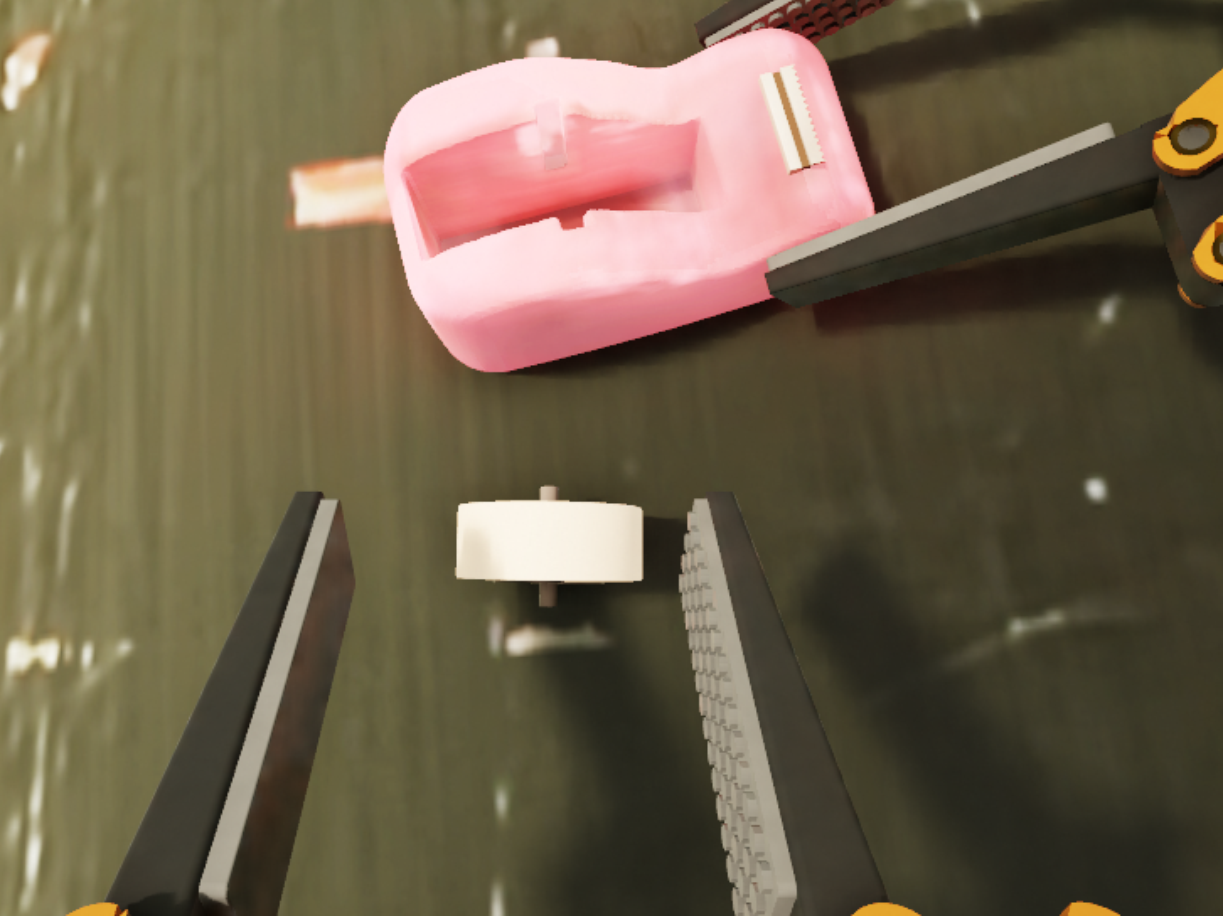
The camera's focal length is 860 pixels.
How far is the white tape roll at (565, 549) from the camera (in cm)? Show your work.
Real size: about 3.8 cm
Edge pixels: (456, 541), (641, 541)
Apparent size = 641 - 456 = 185 px
Depth = focal length * real size / apparent size = 860 * 3.8 / 185 = 17.7 cm
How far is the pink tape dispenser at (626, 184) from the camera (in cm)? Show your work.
Real size: about 9.7 cm
Edge pixels: (399, 245), (847, 126)
Apparent size = sqrt((847 - 399)^2 + (245 - 126)^2) = 464 px
Depth = focal length * real size / apparent size = 860 * 9.7 / 464 = 18.0 cm
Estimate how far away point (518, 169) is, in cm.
18.9
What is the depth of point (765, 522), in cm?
20.1
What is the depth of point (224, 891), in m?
0.09
